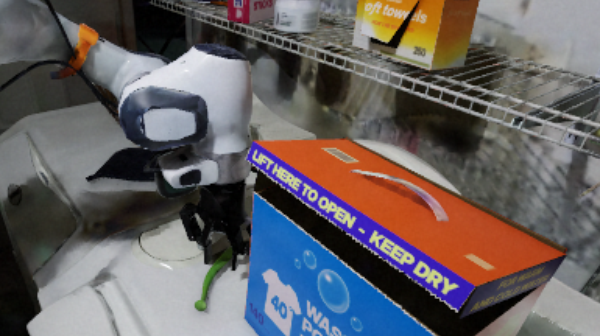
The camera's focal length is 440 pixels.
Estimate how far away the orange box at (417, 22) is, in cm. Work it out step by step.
Actual size: about 19.9 cm
Edge pixels: (357, 14), (472, 30)
Size in pixels = sqrt((472 - 357)^2 + (30 - 14)^2) = 116 px
Depth = focal length * actual size / size in pixels = 440 * 19.9 / 116 = 75.5 cm
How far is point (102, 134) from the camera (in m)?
1.23
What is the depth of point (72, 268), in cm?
82.8
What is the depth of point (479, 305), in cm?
34.8
